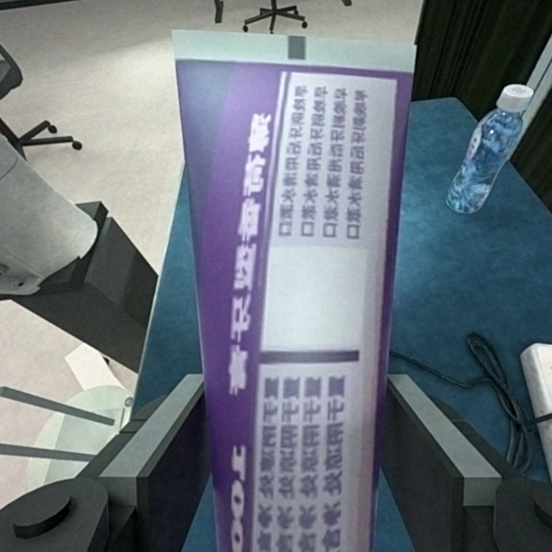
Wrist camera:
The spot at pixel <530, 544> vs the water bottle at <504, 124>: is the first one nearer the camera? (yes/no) Yes
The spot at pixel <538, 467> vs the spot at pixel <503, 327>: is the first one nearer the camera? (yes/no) Yes
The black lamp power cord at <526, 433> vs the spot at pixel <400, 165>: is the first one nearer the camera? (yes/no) No
